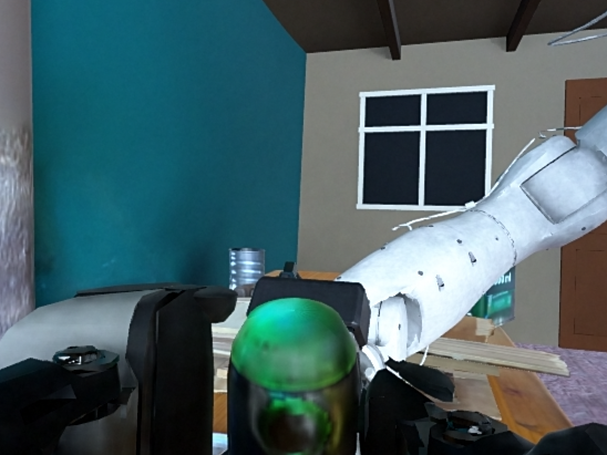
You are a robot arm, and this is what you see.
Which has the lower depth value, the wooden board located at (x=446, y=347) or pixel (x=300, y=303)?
Pixel (x=300, y=303).

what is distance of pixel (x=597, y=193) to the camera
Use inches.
18.3 in.

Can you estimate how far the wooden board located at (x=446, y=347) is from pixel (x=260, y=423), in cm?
60.8 cm.

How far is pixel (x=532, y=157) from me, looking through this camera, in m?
0.485 m.

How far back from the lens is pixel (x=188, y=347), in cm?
7.3 cm.

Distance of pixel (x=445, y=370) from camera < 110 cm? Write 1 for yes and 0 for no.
1

